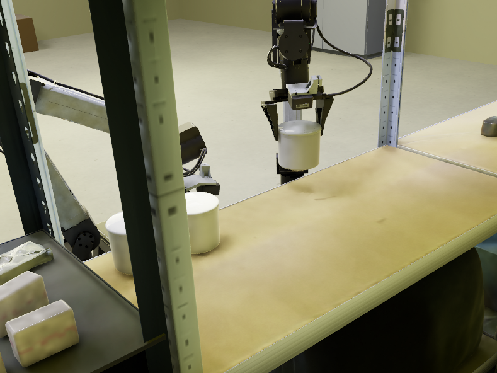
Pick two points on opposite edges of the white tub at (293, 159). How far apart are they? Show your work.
Real size ≈ 8.6 cm
Opposite edges: (278, 152), (319, 150)
Size in the image = √((319 − 278)² + (152 − 150)²) = 41 px
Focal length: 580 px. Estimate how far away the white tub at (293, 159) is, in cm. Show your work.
Depth = focal length × real size ÷ size in the image = 580 × 8.6 ÷ 41 = 121.7 cm
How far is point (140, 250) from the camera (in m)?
0.599
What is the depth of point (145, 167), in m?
0.588
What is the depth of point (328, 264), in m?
0.981
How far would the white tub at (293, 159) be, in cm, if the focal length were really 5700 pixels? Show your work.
Depth = focal length × real size ÷ size in the image = 5700 × 8.6 ÷ 41 = 1195.6 cm
